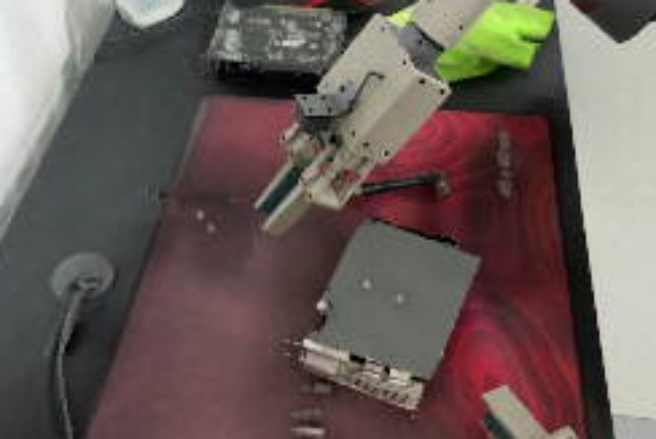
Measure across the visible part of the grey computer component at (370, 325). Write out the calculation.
True span ≈ 15.4 cm
Endpoints: (347, 384), (409, 231)
Apparent span = √((409 - 347)² + (384 - 231)²) = 165 px
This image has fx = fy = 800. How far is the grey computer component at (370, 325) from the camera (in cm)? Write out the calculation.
Depth = focal length × true span / apparent span = 800 × 15.4 / 165 = 74.7 cm
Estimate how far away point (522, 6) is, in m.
1.028
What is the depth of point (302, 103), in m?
0.621
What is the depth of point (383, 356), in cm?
65.3
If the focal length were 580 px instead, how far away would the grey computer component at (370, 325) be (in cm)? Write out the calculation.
Depth = focal length × true span / apparent span = 580 × 15.4 / 165 = 54.1 cm
